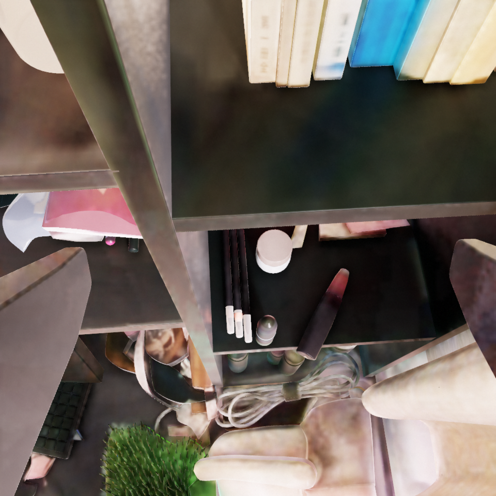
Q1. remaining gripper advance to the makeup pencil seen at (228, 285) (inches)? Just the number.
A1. 14.2

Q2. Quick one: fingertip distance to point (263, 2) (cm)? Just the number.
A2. 13.2

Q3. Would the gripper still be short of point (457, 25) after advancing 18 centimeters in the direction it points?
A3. No.

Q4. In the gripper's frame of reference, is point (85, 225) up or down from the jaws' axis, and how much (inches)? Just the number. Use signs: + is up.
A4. -4.0

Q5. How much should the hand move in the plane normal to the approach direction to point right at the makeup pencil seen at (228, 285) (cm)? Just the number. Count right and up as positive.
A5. (-2.3, -23.1)

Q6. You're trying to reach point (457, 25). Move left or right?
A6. right

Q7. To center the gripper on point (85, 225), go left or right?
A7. left

